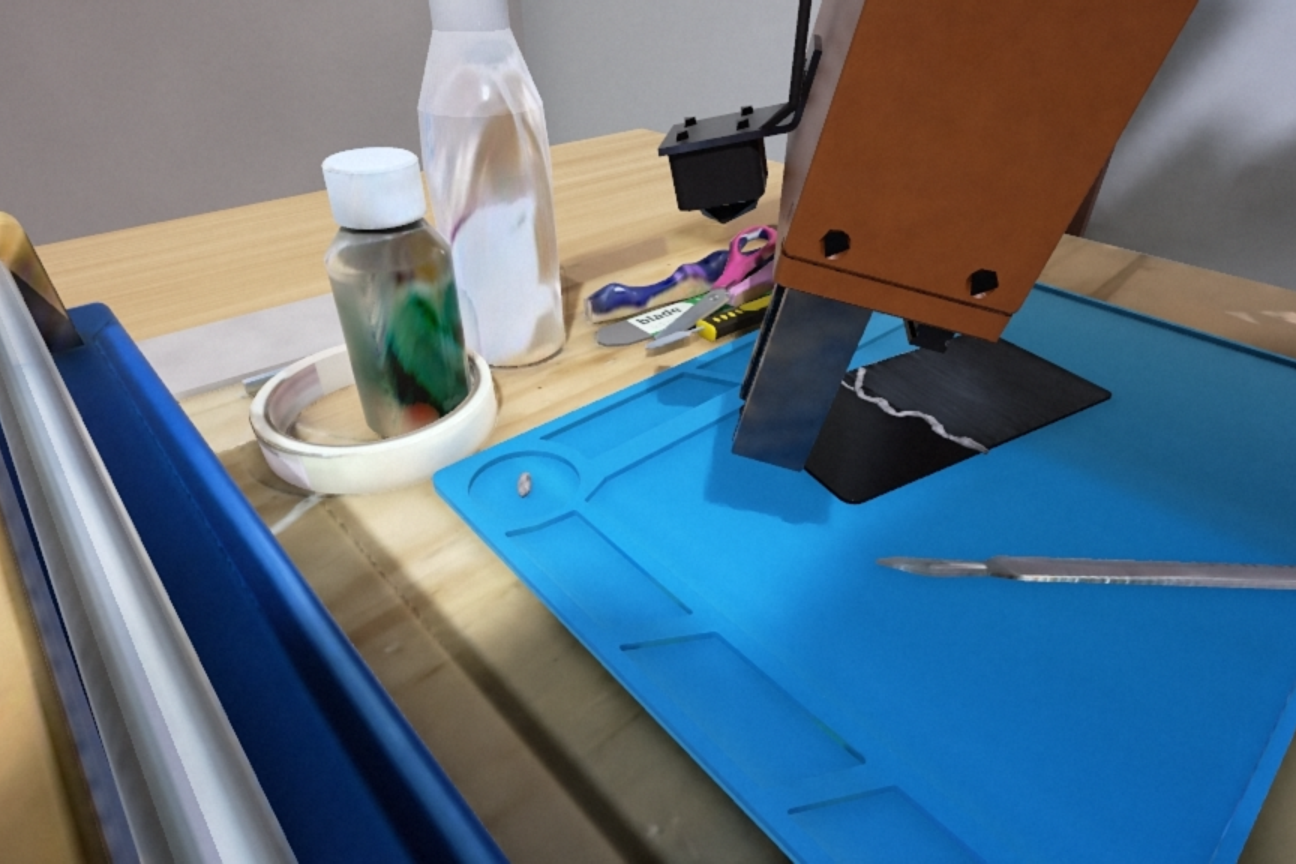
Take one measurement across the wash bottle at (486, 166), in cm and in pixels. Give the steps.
Physical size ≈ 15.5 cm
Edges: (469, 10), (509, 365)
Apparent size = sqrt((509 - 469)^2 + (365 - 10)^2) = 357 px
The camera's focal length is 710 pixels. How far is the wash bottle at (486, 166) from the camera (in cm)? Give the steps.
Depth = focal length * physical size / apparent size = 710 * 15.5 / 357 = 30.8 cm
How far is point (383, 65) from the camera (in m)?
1.36
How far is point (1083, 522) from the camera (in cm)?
26.7
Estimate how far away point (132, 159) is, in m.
1.17
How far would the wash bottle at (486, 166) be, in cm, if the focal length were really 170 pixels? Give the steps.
Depth = focal length * physical size / apparent size = 170 * 15.5 / 357 = 7.4 cm
